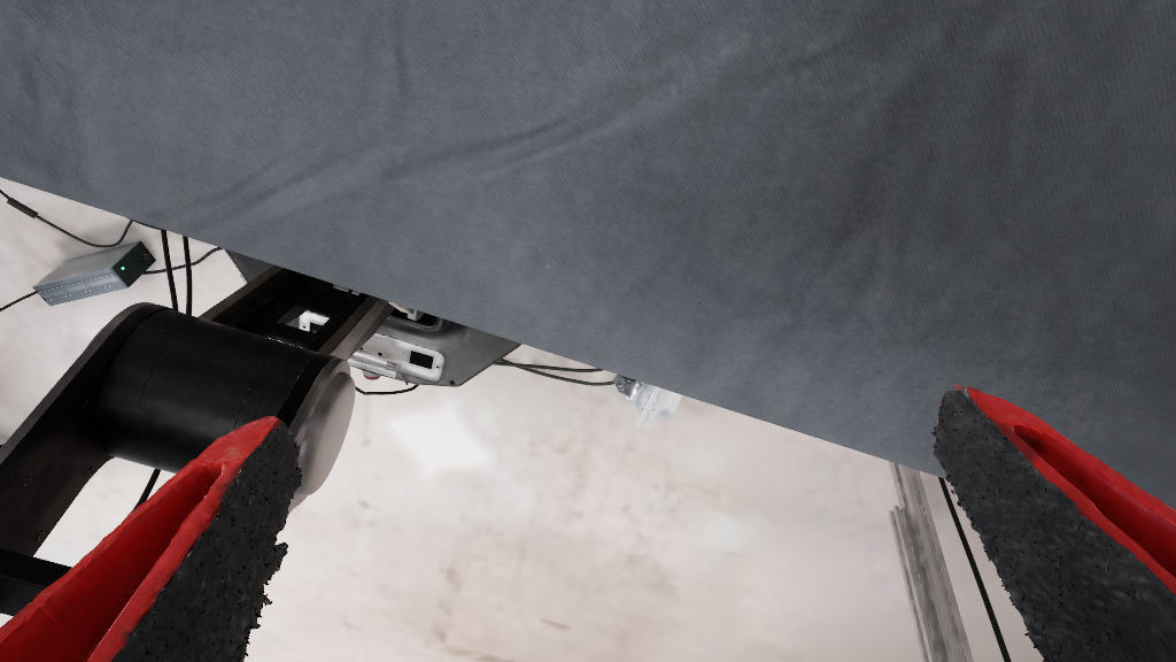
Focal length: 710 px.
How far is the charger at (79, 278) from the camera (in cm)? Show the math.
Physical span ≈ 24.5 cm
Opposite edges: (34, 290), (154, 259)
Span in pixels = √((154 − 34)² + (290 − 259)²) = 124 px
Depth = focal length × physical span / span in pixels = 710 × 24.5 / 124 = 140.3 cm
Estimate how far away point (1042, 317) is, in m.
0.240
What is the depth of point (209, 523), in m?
0.078
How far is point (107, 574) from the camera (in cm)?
7.4
